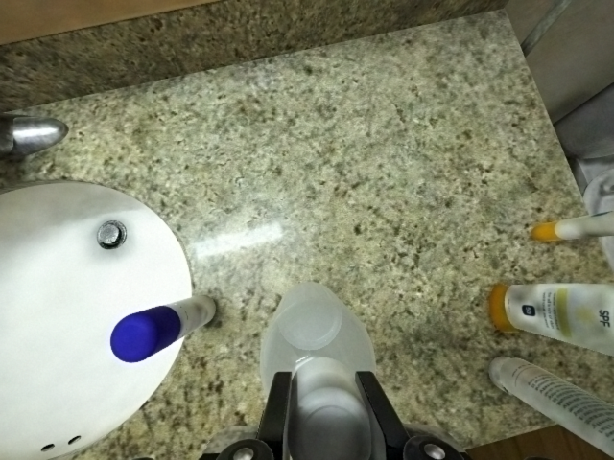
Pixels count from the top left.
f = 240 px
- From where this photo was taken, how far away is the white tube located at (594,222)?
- about 24 cm
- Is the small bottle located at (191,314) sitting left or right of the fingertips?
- left
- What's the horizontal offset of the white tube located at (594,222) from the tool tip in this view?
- right by 28 cm
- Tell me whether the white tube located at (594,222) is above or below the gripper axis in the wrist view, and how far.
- up by 9 cm
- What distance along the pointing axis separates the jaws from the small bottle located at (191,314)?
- about 14 cm
